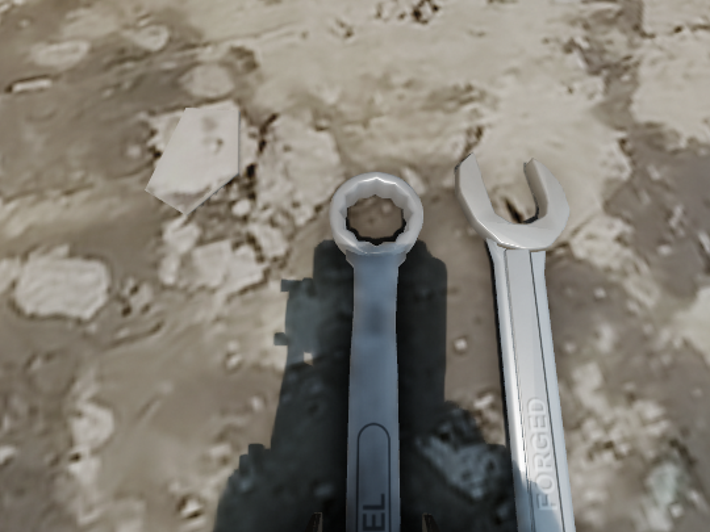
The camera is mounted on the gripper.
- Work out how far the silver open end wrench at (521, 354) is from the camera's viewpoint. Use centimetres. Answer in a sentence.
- The silver open end wrench at (521, 354) lies at roughly 10.8 centimetres from the camera.
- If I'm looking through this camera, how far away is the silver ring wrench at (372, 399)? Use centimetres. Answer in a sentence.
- The silver ring wrench at (372, 399) is at a depth of 10.7 centimetres.
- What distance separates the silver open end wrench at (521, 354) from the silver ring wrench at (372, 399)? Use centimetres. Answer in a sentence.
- The 3D distance between the silver open end wrench at (521, 354) and the silver ring wrench at (372, 399) comes to 5.0 centimetres.
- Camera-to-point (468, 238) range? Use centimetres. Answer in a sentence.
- The distance between the lens and point (468, 238) is 12.4 centimetres.
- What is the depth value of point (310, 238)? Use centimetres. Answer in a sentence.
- The estimated depth of point (310, 238) from the camera is 12.7 centimetres.
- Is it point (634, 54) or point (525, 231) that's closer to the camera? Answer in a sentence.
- In the comparison between point (634, 54) and point (525, 231), the closer to the camera is point (525, 231).
